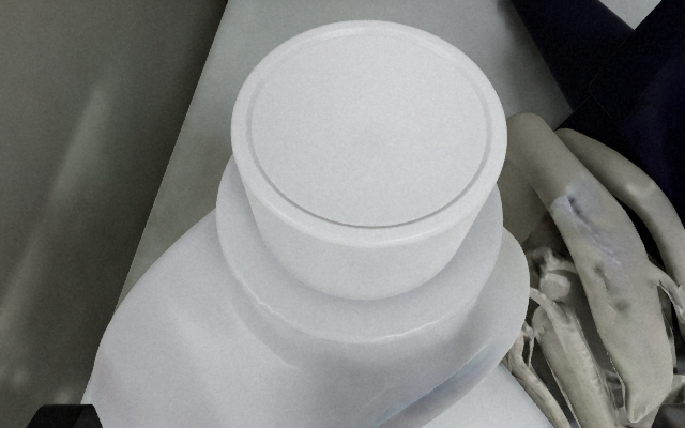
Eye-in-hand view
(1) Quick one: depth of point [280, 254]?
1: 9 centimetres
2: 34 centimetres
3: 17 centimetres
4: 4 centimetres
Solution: 1
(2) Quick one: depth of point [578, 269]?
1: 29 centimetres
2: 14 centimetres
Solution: 1
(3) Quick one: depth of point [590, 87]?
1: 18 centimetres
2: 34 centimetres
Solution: 2
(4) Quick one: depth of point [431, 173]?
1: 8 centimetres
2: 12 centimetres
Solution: 1
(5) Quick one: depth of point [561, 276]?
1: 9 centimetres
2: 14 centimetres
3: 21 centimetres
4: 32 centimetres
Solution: 4
